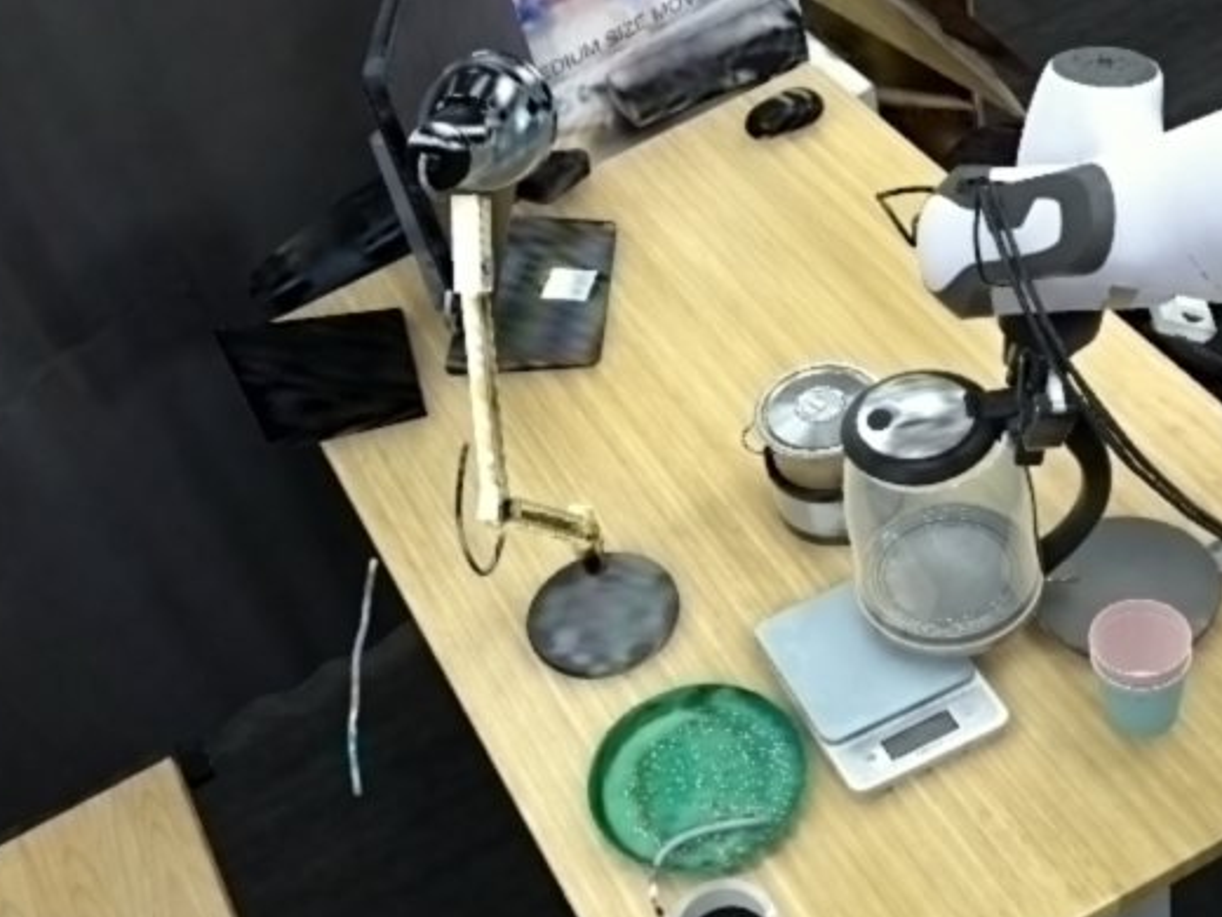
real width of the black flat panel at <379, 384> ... 0.7 feet
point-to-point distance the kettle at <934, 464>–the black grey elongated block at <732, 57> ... 3.3 feet
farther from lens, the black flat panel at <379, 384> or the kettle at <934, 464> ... the black flat panel
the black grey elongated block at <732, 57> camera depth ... 7.4 feet
